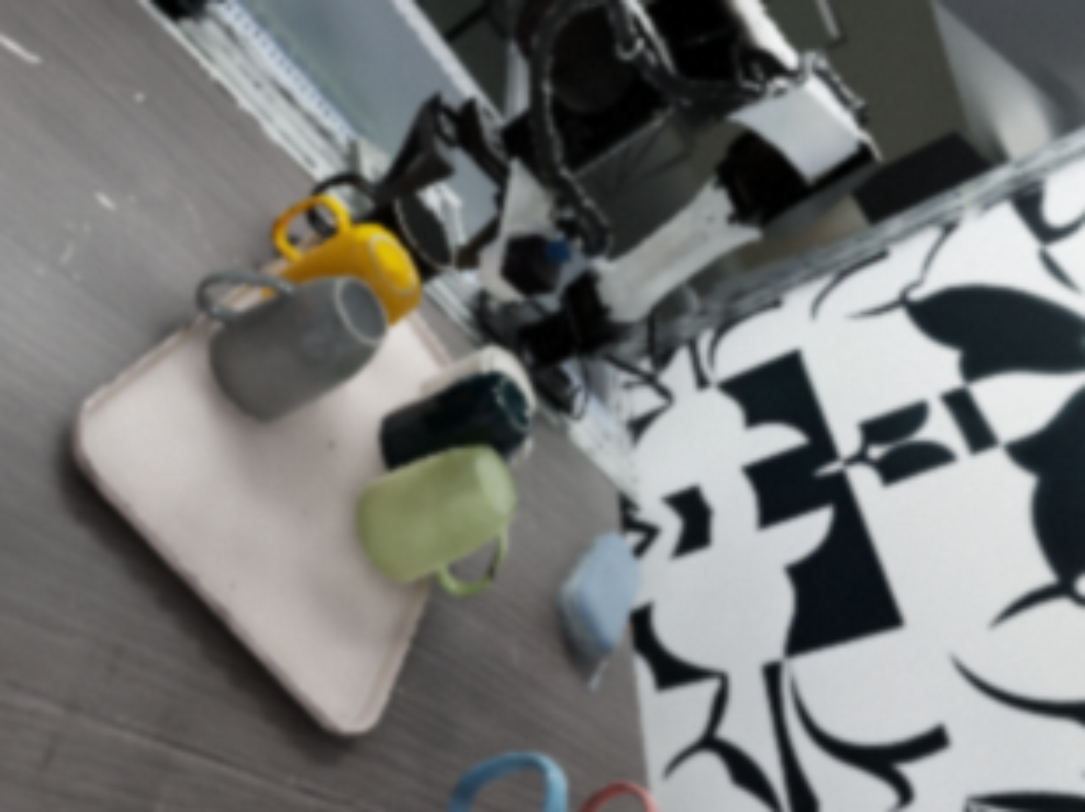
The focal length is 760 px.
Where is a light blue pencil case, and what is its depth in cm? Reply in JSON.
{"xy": [610, 568], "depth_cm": 83.4}
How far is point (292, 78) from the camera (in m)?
0.777
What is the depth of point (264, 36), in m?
0.765
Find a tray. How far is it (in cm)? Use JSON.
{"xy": [152, 425], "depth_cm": 45.3}
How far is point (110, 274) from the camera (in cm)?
48.0
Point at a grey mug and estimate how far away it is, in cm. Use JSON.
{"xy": [281, 372], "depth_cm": 49.3}
